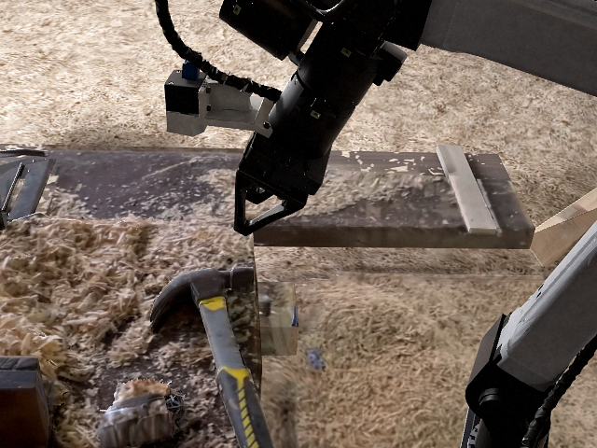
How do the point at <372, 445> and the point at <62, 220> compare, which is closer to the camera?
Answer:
The point at <62, 220> is closer.
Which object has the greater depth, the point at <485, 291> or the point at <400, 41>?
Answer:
The point at <485, 291> is farther.
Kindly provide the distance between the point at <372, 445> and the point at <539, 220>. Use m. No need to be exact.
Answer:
Straight line: 1.2 metres.
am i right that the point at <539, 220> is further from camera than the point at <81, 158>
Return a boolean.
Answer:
true
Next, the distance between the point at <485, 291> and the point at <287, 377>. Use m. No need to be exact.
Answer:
Just about 0.8 metres.
